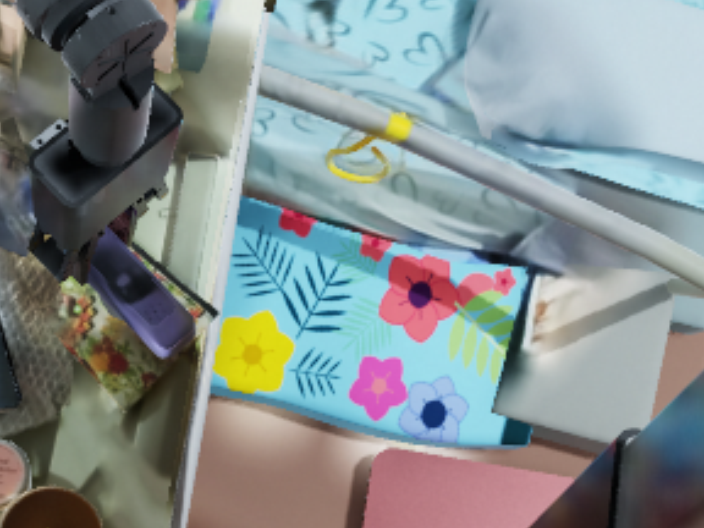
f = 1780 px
Seen from the camera, the bubble wrap sheet at (x=30, y=311) lies at a depth of 4.3ft.
Measured point to point, the spot at pixel (x=118, y=275) and the spot at pixel (x=587, y=490) are 2.1ft apart.
The distance from the camera to the spot at pixel (x=23, y=201) is 4.4ft.
The distance from the spot at pixel (x=23, y=201) to the bubble wrap sheet at (x=30, y=311) is 0.3ft.
Depth-wise, of the spot at pixel (x=609, y=451) and the spot at pixel (x=429, y=517), the nearer is the spot at pixel (x=609, y=451).
In this photo, of the spot at pixel (x=72, y=372) and the spot at pixel (x=96, y=162), the more distant one is the spot at pixel (x=72, y=372).
